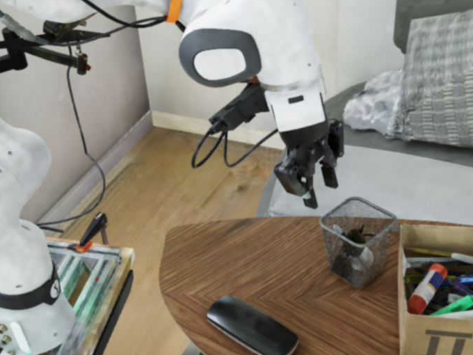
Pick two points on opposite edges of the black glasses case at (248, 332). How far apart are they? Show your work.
Real size ≈ 6.5 cm
Endpoints: (241, 345), (262, 311)
Size in the image = √((262 - 241)² + (345 - 311)²) = 40 px
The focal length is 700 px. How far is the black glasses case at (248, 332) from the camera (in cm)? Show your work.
Distance from the camera = focal length × real size / size in the image = 700 × 6.5 / 40 = 113.8 cm
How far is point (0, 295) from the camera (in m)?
1.22
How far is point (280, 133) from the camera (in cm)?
100.2
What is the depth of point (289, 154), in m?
1.01
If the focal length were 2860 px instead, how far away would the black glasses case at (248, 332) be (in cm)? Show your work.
Distance from the camera = focal length × real size / size in the image = 2860 × 6.5 / 40 = 464.8 cm
